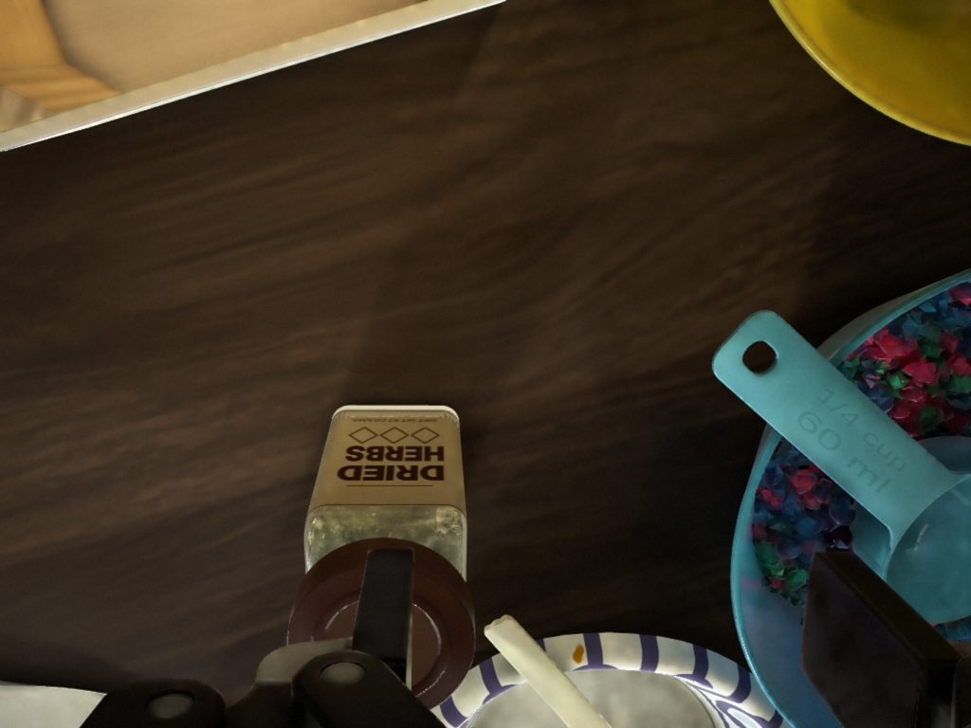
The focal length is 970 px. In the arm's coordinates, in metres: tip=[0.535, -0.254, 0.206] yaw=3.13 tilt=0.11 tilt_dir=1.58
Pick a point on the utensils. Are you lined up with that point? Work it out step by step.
Utensils: pixel (550, 687)
Spot straight below the gripper: (519, 327)
Offset right in the image ≈ 0.011 m
Offset up in the image ≈ -0.108 m
Image right, in the arm's axes = (cos(yaw), sin(yaw)) = (cos(3.13), sin(3.13)) = (-1.000, 0.012)
Image up, in the arm's axes = (-sin(yaw), cos(yaw)) = (-0.012, -1.000)
Move = offset right × image right + offset up × image up = 0.011 × (-1.000, 0.012) + (-0.108) × (-0.012, -1.000) = (-0.010, 0.108) m
New position = tip + move = (0.535, -0.254) + (-0.010, 0.108) = (0.525, -0.146) m
Distance to move = √((-0.010)² + 0.108²) = 0.108 m
Lined up (within 0.02 m)? 0.108 ≥ 0.02, so no
